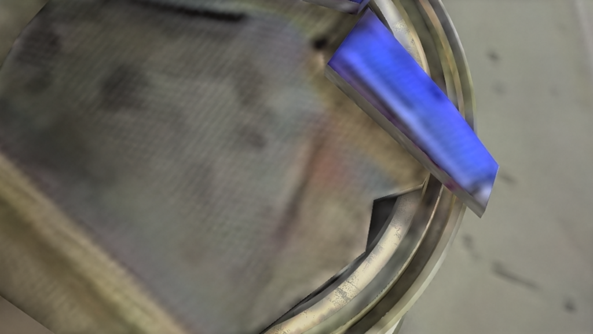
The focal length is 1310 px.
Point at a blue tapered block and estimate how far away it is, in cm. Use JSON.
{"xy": [409, 105], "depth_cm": 32.6}
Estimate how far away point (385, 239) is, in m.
0.33
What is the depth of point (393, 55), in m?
0.33
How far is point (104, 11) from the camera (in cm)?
33.7
